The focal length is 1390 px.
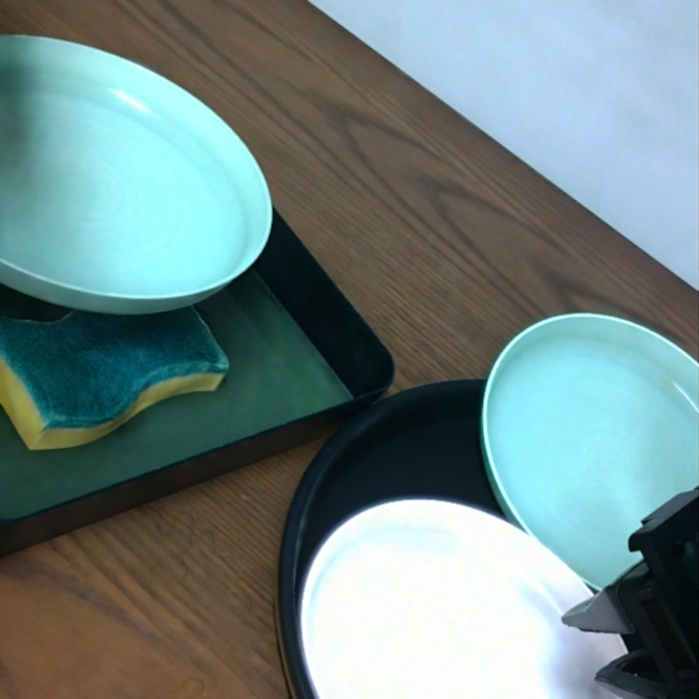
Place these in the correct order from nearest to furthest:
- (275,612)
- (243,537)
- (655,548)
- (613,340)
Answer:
(655,548)
(275,612)
(243,537)
(613,340)

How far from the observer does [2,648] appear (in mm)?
598

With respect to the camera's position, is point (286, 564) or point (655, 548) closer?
point (655, 548)

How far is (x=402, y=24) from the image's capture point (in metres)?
1.033

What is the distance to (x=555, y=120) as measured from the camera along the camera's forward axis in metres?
1.011

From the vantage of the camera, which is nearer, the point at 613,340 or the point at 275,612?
the point at 275,612

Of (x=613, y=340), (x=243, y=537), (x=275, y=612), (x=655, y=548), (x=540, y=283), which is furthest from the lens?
(x=540, y=283)

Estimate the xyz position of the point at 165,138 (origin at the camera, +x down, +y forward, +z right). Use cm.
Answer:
(-10.9, 71.8, -9.5)

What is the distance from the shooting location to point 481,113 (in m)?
1.036

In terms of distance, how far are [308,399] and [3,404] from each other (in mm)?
171

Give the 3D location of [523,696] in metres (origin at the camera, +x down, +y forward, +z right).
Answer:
(0.172, 0.691, 0.087)

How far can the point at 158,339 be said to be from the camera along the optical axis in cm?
71.3

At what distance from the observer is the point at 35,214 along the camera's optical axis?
24.98 inches

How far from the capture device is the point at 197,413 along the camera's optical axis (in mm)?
721

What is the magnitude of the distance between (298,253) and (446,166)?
0.234 m

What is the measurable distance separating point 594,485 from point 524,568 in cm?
8.3

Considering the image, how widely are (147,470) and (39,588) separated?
8.5 centimetres

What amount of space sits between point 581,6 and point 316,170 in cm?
22.1

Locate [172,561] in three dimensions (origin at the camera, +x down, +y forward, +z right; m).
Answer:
(0.101, 0.663, -0.085)

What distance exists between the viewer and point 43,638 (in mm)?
609

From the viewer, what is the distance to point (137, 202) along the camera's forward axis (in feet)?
2.200

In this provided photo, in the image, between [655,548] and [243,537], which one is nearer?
[655,548]

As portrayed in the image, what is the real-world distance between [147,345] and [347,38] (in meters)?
0.425
